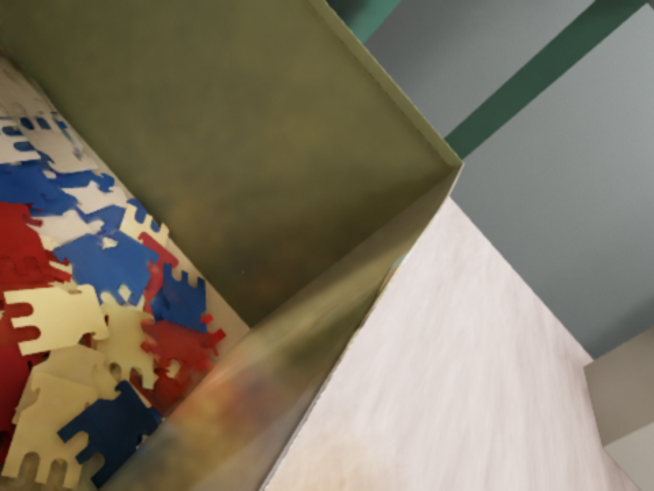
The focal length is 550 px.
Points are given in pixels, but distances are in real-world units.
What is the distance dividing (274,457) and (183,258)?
0.515 m

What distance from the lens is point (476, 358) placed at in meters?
1.328

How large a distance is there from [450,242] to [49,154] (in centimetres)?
141.7

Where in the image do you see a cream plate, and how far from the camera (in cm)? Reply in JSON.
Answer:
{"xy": [33, 437], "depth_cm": 40.5}

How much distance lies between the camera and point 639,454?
1.544m

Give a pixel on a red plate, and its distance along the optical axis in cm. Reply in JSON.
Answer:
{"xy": [4, 336], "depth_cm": 42.8}

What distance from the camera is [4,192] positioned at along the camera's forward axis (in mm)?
512

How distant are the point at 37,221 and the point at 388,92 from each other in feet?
1.174

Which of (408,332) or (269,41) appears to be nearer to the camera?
(269,41)

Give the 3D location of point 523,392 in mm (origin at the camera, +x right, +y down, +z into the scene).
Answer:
(509, 378, 1412)

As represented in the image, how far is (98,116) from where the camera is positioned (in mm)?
624

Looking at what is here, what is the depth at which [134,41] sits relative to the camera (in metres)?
0.574

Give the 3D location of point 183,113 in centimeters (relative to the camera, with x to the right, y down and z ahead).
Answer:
(-15.3, -14.0, 58.3)

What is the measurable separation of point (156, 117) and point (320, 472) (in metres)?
0.479

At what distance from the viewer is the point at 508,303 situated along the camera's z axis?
184.6 cm

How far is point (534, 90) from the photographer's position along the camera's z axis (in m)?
0.862

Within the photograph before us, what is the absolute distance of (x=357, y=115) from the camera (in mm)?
515

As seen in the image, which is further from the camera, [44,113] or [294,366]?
[44,113]
